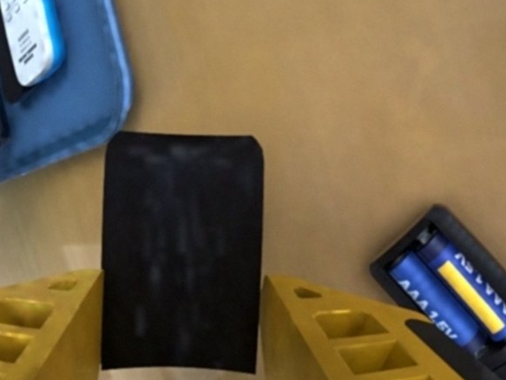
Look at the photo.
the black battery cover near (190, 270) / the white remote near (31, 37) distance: 7 inches
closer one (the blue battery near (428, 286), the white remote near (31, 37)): the blue battery
